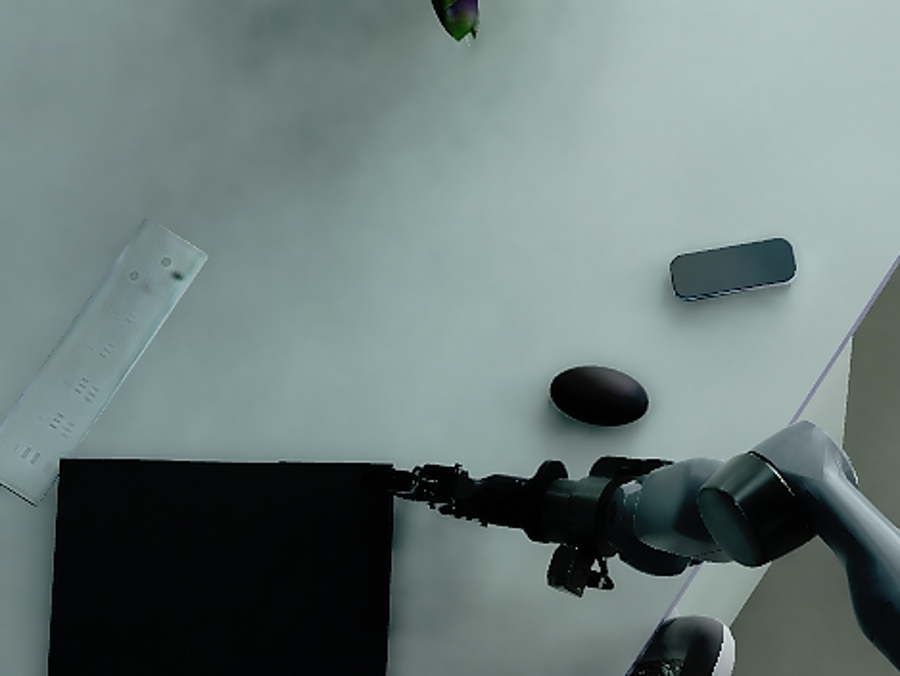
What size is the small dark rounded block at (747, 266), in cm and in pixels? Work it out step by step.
Physical size ≈ 12.2 cm
Edges: (671, 280), (794, 258)
Size in the image = √((794 - 671)² + (280 - 258)²) = 125 px
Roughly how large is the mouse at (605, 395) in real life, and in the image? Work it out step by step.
Physical size ≈ 9.7 cm
Edges: (548, 395), (648, 395)
Size in the image = 648 - 548 = 100 px
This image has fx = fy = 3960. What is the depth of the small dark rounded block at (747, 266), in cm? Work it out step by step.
Depth = focal length · physical size / size in the image = 3960 · 12.2 / 125 = 386.5 cm
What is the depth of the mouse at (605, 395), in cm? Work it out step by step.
Depth = focal length · physical size / size in the image = 3960 · 9.7 / 100 = 384.1 cm
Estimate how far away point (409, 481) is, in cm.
378.2
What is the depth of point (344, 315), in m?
3.90
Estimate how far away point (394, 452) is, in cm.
386.1
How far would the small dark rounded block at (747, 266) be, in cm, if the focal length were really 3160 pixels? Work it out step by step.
Depth = focal length · physical size / size in the image = 3160 · 12.2 / 125 = 308.4 cm
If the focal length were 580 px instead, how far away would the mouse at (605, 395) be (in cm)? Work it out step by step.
Depth = focal length · physical size / size in the image = 580 · 9.7 / 100 = 56.3 cm
